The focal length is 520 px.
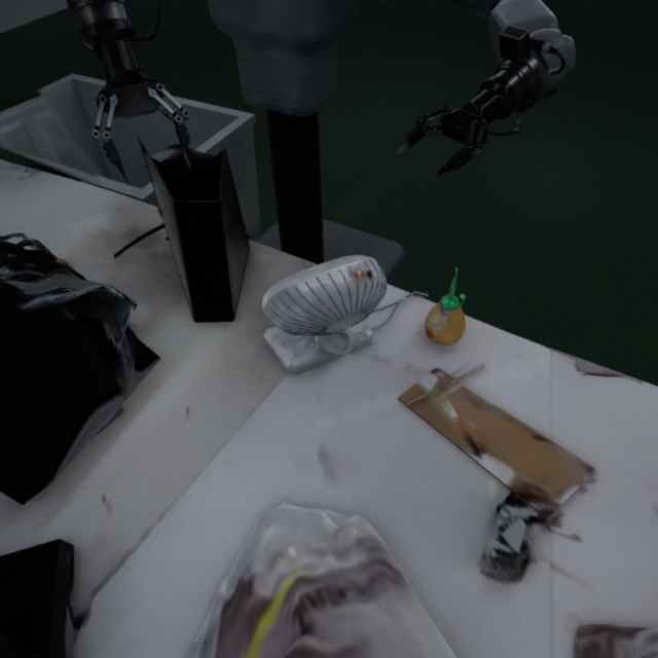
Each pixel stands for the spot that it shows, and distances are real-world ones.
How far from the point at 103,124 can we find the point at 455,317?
66.92 inches

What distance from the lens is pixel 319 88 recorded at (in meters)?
1.152

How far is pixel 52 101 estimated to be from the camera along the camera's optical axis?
178.6 centimetres

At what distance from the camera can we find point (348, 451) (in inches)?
27.01

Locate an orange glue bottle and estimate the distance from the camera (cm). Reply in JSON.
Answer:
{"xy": [437, 326], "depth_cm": 77.1}

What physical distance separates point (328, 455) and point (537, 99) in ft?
2.339

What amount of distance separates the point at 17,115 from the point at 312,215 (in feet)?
3.535

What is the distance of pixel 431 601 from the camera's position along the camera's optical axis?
0.560 metres

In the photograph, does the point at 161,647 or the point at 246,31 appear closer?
the point at 161,647

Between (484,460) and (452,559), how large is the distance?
0.137 m

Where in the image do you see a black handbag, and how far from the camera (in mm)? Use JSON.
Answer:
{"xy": [214, 249], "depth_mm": 745}

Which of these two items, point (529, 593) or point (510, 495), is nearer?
point (529, 593)

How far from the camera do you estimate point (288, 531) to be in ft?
1.894

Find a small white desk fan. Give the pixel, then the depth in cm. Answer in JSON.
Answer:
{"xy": [303, 300], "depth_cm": 63.0}

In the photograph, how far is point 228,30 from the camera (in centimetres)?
110.0

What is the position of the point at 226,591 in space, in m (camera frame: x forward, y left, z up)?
(0.557, 0.110, -0.282)

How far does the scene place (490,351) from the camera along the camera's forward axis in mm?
798

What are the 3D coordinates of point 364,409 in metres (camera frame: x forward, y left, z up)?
(0.731, -0.050, -0.114)

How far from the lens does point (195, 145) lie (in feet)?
5.768

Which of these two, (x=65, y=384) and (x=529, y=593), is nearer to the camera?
(x=529, y=593)
